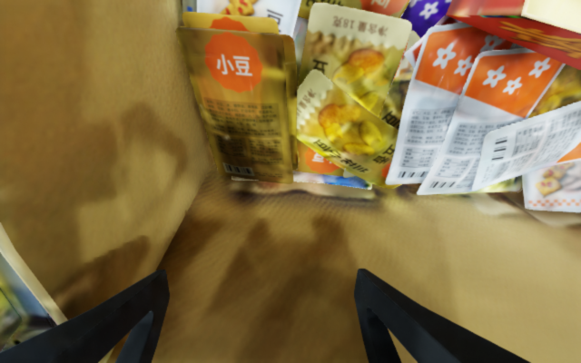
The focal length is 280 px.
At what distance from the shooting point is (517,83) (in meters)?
0.178

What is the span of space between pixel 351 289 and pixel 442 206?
130mm

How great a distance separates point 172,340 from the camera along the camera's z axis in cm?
12.3

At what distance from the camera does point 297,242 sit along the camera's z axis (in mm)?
184

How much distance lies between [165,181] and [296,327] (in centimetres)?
10.8

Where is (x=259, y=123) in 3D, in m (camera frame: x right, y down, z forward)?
(-0.022, -0.041, 0.199)

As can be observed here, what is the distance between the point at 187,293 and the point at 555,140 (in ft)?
0.893

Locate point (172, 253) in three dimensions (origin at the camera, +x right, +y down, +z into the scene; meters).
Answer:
(-0.070, 0.043, 0.167)

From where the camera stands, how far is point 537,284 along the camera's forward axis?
17.1cm

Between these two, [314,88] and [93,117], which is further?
[314,88]

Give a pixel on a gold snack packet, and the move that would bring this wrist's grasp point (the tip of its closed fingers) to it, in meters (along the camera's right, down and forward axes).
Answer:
(215, 60), offset (-0.036, -0.114, 0.061)

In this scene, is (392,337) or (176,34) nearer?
(392,337)

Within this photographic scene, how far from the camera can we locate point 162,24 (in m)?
0.150

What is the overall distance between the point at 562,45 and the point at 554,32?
0.025 metres

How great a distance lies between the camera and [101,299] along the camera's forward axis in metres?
0.111

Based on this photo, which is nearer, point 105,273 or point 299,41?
point 105,273

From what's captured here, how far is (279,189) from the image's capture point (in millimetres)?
240

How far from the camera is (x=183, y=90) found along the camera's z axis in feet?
0.613
